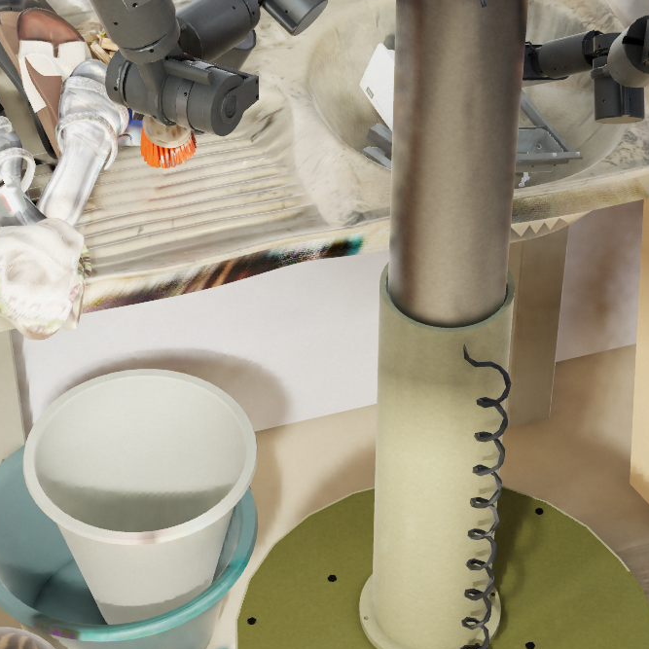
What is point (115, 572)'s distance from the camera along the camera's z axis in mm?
3098

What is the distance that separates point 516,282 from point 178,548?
721 millimetres

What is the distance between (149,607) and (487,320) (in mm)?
975

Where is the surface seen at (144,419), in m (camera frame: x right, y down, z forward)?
(-0.273, 0.145, 3.250)

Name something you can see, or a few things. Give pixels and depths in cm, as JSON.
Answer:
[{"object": "white towel", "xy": [26, 273], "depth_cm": 251.7}, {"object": "white pail", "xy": [132, 452], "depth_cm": 327.9}]

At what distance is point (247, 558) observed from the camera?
3113 millimetres

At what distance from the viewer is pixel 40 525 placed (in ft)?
10.882

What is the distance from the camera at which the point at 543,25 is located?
2.995m

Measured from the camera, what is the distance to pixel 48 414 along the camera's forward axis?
10.345ft

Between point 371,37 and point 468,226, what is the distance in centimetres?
74.4

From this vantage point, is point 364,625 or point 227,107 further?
point 364,625

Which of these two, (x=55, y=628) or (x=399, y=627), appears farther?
(x=55, y=628)

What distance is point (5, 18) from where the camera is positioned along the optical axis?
278.5 cm

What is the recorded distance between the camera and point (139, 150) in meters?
2.847

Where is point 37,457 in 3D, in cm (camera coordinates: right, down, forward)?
(-41.6, 19.3, 310.2)

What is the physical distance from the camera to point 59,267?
2523mm

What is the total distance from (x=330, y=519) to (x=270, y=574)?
12.9 centimetres

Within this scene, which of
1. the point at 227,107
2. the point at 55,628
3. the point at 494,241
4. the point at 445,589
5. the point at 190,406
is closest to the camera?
the point at 227,107
